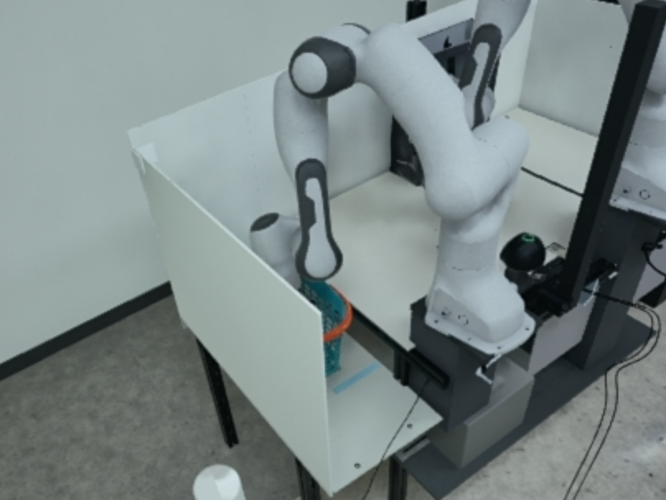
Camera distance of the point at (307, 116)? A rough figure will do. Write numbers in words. four feet
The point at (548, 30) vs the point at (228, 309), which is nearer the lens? the point at (228, 309)
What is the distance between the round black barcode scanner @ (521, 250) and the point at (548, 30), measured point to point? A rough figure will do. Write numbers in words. three feet
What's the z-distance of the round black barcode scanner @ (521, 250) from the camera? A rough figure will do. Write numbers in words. five feet
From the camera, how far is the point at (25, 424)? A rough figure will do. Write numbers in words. seven feet
